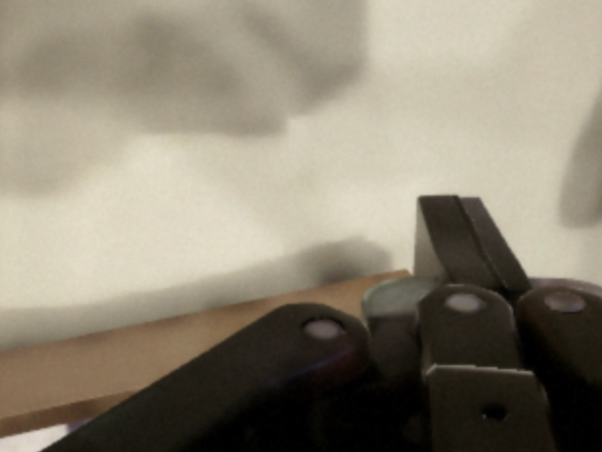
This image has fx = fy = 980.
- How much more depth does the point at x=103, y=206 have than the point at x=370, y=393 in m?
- 0.106m, approximately.
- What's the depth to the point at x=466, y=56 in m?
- Around 0.243m.
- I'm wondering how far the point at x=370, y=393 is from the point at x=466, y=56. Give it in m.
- It comes to 0.144m.
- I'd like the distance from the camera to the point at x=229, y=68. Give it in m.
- I'd estimate 0.222m.
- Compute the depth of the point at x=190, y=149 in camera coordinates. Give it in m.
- About 0.225m from the camera.
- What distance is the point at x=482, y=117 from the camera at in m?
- Somewhere near 0.250m.
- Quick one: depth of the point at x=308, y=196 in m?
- Close to 0.239m.
